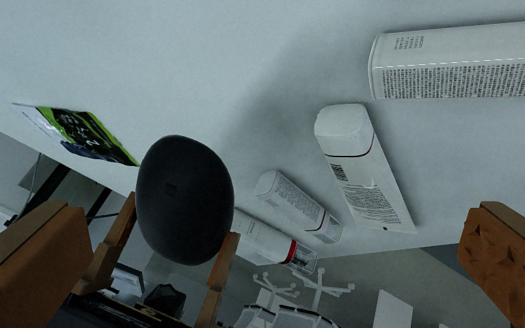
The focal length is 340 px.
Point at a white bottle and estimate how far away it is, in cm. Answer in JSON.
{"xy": [281, 190], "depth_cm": 35.0}
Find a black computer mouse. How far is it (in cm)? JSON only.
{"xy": [191, 234], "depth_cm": 18.9}
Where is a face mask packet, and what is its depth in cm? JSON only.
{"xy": [52, 124], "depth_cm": 46.0}
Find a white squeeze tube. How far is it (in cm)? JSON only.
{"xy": [363, 188], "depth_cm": 27.3}
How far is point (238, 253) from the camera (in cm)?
70.8
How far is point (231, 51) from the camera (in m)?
0.24
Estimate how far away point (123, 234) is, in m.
0.21
